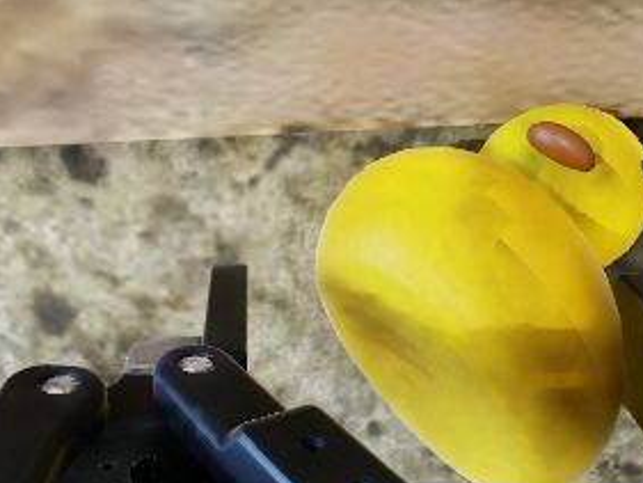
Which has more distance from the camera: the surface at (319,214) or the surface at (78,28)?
The surface at (319,214).
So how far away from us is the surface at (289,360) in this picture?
20.9 cm.
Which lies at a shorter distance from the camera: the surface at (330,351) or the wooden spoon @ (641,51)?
The wooden spoon @ (641,51).
